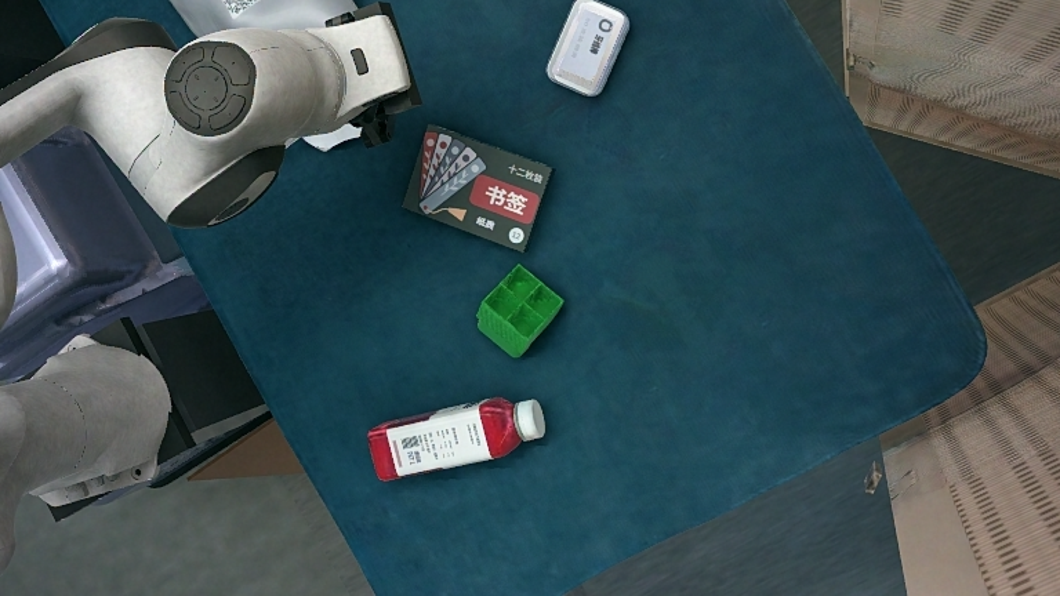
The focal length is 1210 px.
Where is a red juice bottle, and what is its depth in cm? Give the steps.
Location: (468, 432)
Edges: (371, 455), (518, 422)
Size in the image = √((518 − 371)² + (455 − 422)²) = 151 px
Physical size ≈ 16.4 cm
Distance from the camera = focal length × physical size ÷ size in the image = 1210 × 16.4 ÷ 151 = 131.4 cm
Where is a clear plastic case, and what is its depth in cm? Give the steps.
Location: (584, 53)
Edges: (569, 88), (605, 4)
Size in the image = √((605 − 569)² + (88 − 4)²) = 91 px
Physical size ≈ 9.0 cm
Distance from the camera = focal length × physical size ÷ size in the image = 1210 × 9.0 ÷ 91 = 119.7 cm
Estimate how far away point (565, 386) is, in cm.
129.0
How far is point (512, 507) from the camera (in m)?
1.317
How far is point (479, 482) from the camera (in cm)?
132.4
